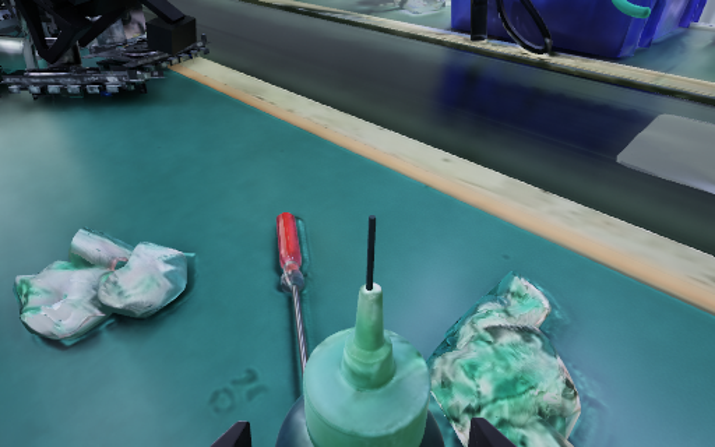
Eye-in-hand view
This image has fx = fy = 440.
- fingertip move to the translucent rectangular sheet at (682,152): 25.9cm to the right / 2.3cm up / 27.0cm forward
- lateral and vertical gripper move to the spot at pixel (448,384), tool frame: 3.3cm to the right / 2.5cm down
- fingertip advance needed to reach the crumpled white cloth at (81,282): 9.0cm
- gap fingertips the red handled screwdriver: 11.7cm
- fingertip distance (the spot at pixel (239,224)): 17.3cm
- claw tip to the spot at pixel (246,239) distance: 15.7cm
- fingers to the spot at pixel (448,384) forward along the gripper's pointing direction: 5.1cm
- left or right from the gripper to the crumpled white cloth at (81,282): left
